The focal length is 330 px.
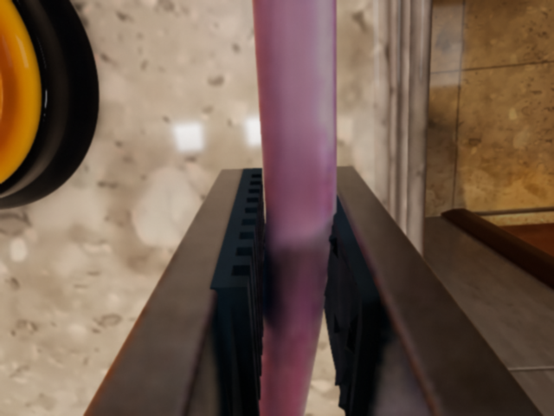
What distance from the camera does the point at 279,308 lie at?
0.06 metres

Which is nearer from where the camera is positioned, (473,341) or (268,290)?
(473,341)

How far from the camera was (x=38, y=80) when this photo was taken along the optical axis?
0.10 metres

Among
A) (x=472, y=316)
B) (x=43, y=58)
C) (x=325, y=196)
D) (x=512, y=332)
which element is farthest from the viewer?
(x=472, y=316)

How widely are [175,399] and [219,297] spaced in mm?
12

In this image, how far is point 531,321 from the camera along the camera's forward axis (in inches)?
18.97

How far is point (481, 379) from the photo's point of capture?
0.03 m

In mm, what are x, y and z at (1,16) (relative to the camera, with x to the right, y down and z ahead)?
(-77, -53, 93)

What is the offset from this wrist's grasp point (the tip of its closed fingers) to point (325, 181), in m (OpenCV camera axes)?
(0.005, -0.006, -0.027)

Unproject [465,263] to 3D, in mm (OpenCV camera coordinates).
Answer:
(376, 110, 666)

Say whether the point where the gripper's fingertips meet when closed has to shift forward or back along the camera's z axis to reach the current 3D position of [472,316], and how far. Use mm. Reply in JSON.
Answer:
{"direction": "forward", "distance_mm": 426}

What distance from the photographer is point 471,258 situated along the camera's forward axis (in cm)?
68.2

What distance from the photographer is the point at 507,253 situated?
669mm

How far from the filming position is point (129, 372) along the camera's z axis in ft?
0.09

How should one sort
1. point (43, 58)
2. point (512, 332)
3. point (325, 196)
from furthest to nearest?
point (512, 332) > point (43, 58) > point (325, 196)

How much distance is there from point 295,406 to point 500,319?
1.797 ft

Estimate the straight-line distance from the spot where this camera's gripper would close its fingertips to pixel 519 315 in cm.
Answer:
57.5

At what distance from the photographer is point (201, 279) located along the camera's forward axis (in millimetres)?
37

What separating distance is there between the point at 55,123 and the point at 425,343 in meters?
0.12

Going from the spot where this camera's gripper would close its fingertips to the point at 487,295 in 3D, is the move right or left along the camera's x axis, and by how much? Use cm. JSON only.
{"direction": "right", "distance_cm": 34.6}

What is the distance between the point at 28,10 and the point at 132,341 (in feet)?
0.38

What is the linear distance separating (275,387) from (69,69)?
115 mm

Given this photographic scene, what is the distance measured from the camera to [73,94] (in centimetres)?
11.3

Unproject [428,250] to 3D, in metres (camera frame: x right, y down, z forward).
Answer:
(0.335, 0.094, 0.734)

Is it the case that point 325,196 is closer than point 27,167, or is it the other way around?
point 325,196

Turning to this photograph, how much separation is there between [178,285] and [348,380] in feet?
0.08

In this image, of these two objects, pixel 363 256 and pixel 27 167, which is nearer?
pixel 363 256
